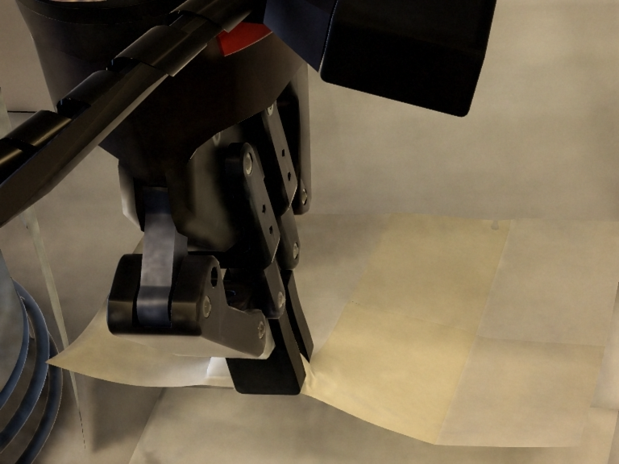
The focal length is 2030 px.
Q1. Of the wire paper towel holder seen at [33, 311] and the point at [274, 125], which is a longer way from the camera? Reply in plain English.
A1. When the wire paper towel holder seen at [33, 311] and the point at [274, 125] are compared by camera distance, the farther is the wire paper towel holder seen at [33, 311].

Q2. Which of the point at [207, 445] and the point at [6, 148] is at the greater distance from the camera? Reply in plain English.
A2. Of the point at [207, 445] and the point at [6, 148], the one with the larger depth is the point at [207, 445].

Q3. What distance separates the point at [583, 231] from the camera? Reply in plain English.
A3. The point at [583, 231] lies at roughly 74.2 cm from the camera.

Q4. Estimate the camera's range to the point at [131, 6]. Reply in plain English.
A4. From where the picture was taken, the point at [131, 6] is about 50.5 cm away.

